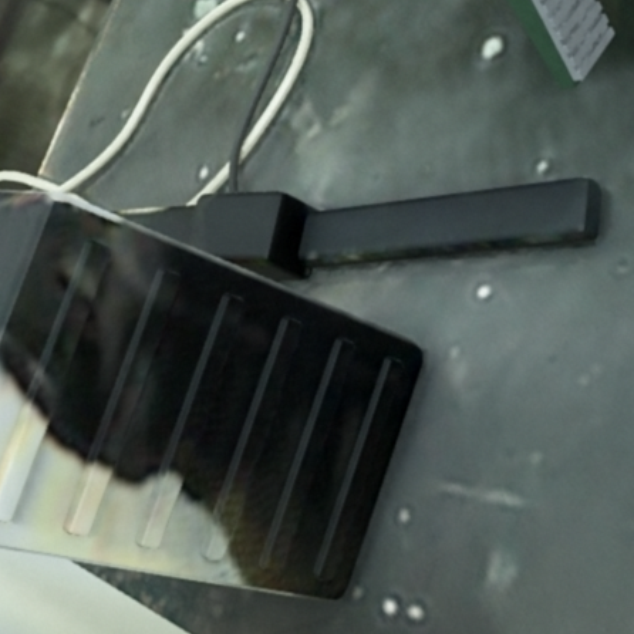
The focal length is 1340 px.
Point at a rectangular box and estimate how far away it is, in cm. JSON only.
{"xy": [245, 418], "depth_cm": 41.6}
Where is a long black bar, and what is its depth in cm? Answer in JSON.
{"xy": [259, 230], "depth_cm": 51.8}
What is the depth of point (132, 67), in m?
0.659
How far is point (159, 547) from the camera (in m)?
0.398
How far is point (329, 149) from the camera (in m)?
0.553
